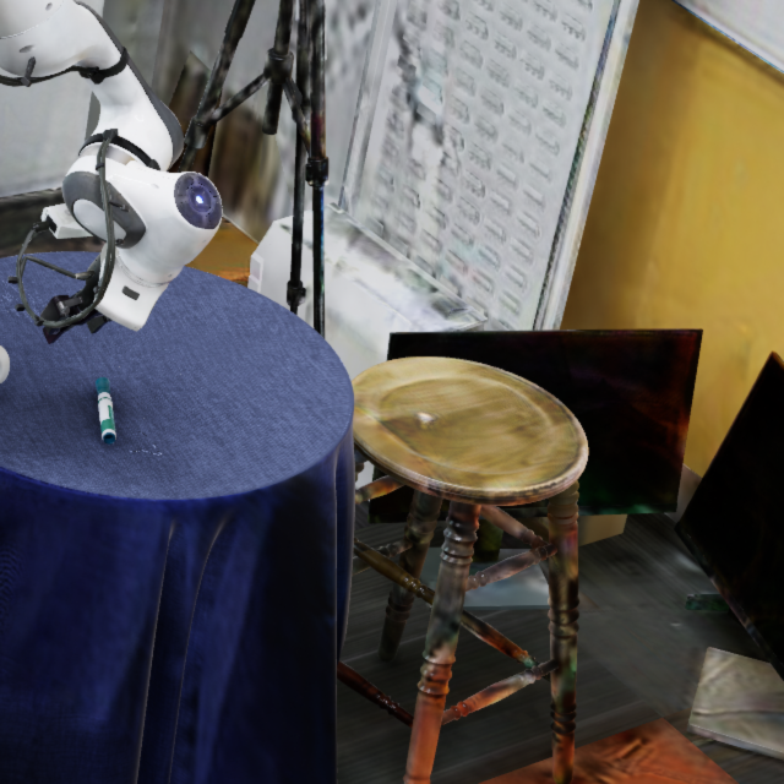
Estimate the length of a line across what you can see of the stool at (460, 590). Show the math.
True size: about 50.8 cm
Opposite edges: (455, 719), (471, 361)
Apparent size = sqrt((471 - 455)^2 + (719 - 361)^2) = 358 px
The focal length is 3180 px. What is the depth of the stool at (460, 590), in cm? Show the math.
Distance from the camera = focal length * true size / apparent size = 3180 * 50.8 / 358 = 451.2 cm
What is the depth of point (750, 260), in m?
5.133
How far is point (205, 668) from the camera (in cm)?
411.4
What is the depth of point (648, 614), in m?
5.158
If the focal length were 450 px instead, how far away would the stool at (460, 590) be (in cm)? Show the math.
Distance from the camera = focal length * true size / apparent size = 450 * 50.8 / 358 = 63.9 cm
